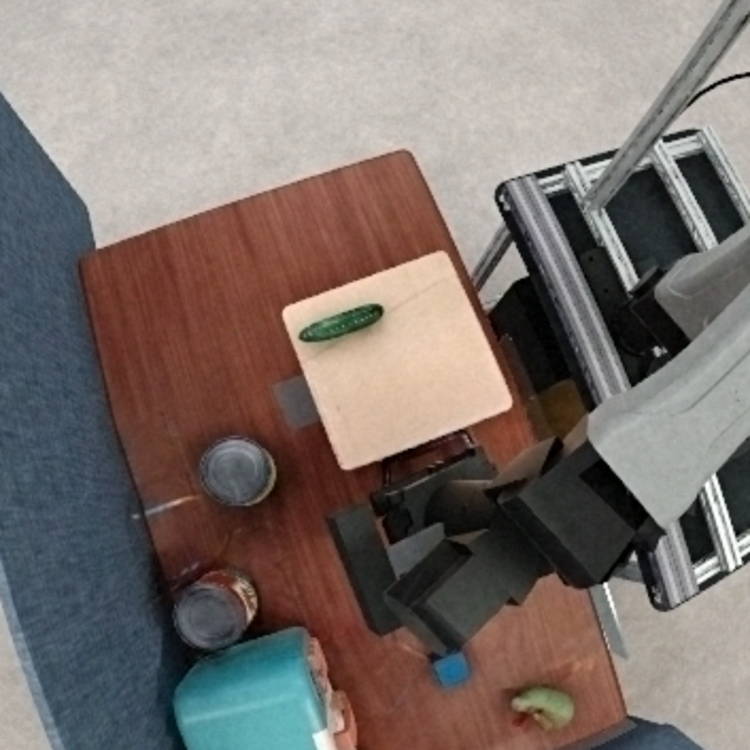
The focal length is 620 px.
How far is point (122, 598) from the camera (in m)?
0.46
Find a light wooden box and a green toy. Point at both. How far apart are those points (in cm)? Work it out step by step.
Light wooden box: pixel (423, 368), depth ~ 51.2 cm
Green toy: pixel (540, 702), depth ~ 48.3 cm
Difference in the image plane ~ 35.2 cm
Depth difference = 51.2 - 48.3 = 2.9 cm
Straight-line distance = sqrt(difference in the image plane**2 + depth difference**2) = sqrt(35.2**2 + 2.9**2) = 35.3 cm
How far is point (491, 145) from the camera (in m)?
1.46
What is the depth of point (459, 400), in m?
0.50
